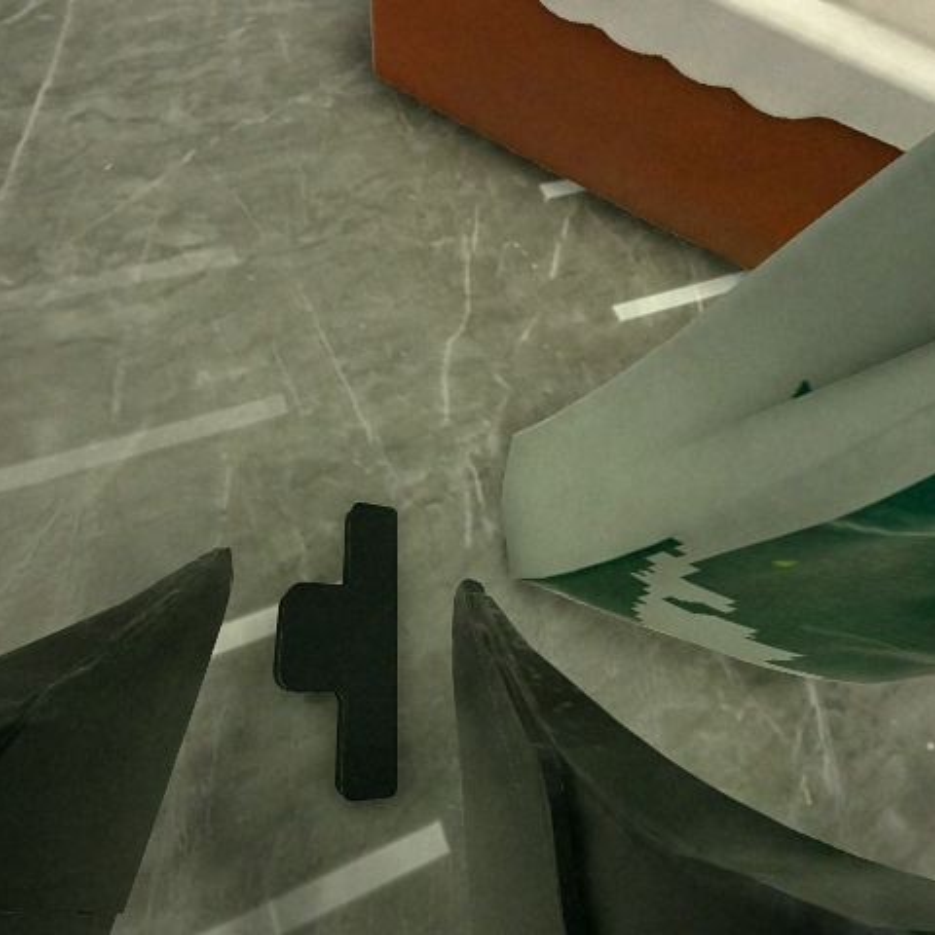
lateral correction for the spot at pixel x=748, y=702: right
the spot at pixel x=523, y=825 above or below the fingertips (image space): below
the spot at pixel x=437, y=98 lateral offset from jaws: right 0.8 inches
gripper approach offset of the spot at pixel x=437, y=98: 11.1 inches
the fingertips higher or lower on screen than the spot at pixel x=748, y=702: higher
